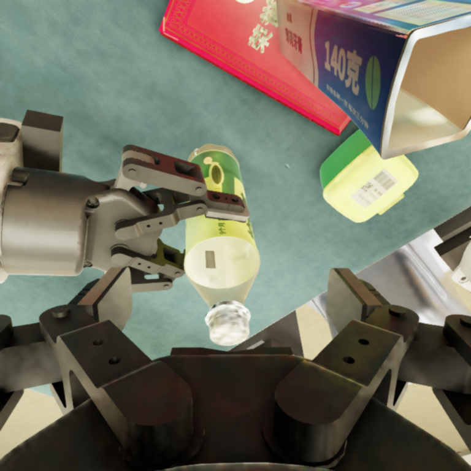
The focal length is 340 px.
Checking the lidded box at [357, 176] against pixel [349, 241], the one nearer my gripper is the lidded box at [357, 176].
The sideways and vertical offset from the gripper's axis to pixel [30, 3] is 18.4 centimeters left and 18.4 centimeters up.
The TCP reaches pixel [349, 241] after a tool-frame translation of 17.8 centimeters right, 8.5 centimeters down and 34.3 centimeters forward.
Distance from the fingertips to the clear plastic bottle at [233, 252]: 9.9 centimeters.
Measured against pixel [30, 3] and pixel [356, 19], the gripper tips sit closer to pixel [356, 19].
